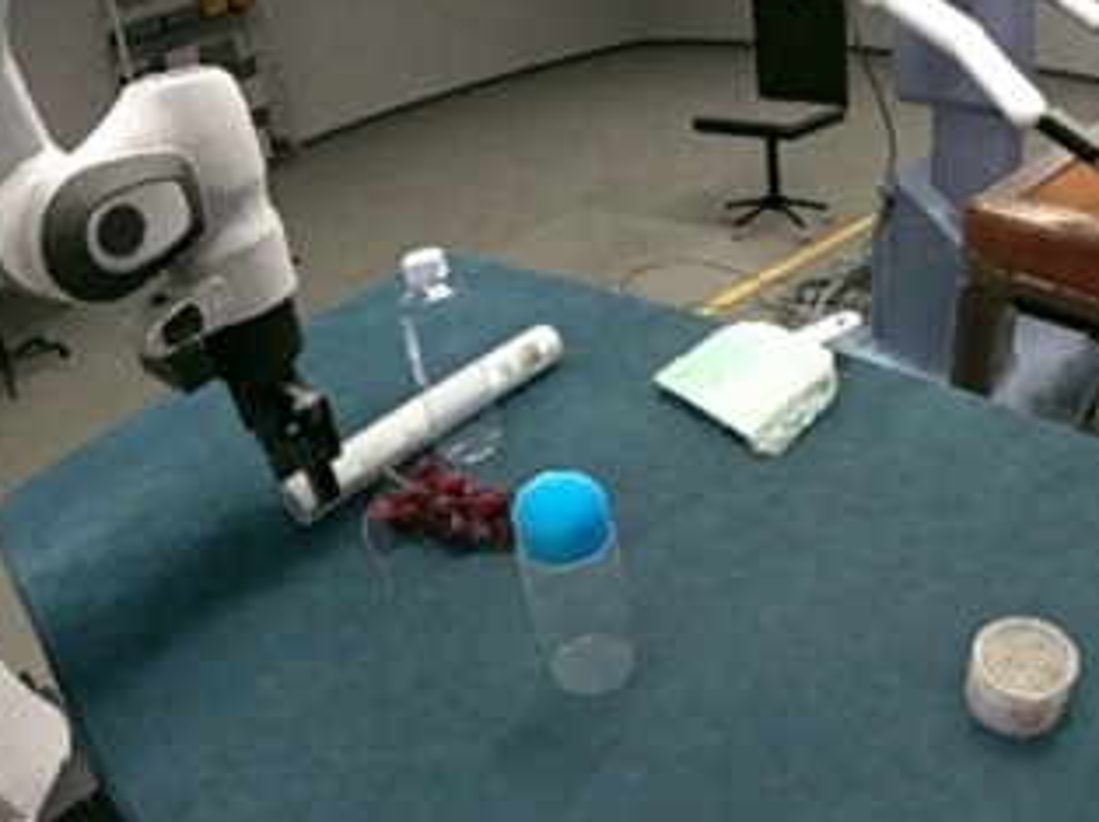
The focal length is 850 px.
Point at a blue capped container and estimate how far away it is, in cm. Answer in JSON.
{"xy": [600, 659], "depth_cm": 47.4}
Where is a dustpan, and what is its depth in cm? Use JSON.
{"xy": [775, 379], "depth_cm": 70.4}
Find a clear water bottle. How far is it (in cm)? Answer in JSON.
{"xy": [428, 341], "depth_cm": 62.3}
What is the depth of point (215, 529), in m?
0.669
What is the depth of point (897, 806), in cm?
41.0
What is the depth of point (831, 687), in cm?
47.9
